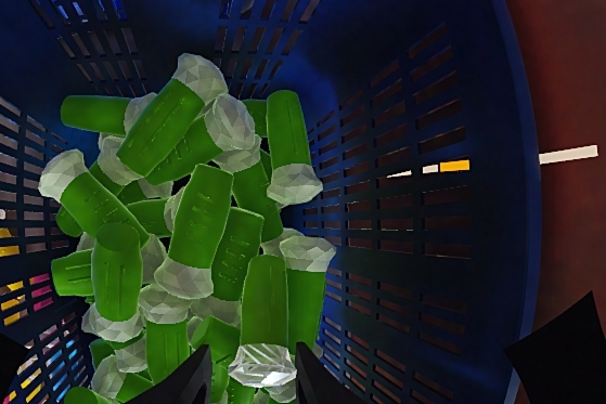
how much left or right till im lined up with the blue basket at <339, 48>
Right 1.4in

from the fingertips, is the green cylinder at <149, 146> under 2in away
True or false?
False

How much does the wrist need to advance for the fingertips to be even with the blue basket at <339, 48>?
Approximately 1.5in

